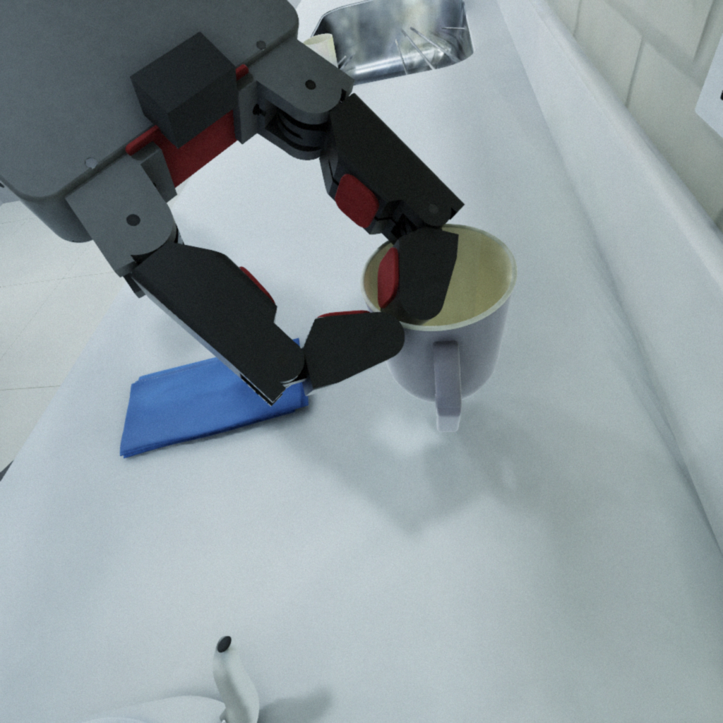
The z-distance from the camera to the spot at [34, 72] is 19.5 cm.
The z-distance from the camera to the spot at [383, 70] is 141.9 cm.
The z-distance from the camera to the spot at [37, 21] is 19.9 cm.
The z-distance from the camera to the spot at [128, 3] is 21.1 cm.
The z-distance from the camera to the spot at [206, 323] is 19.7 cm.
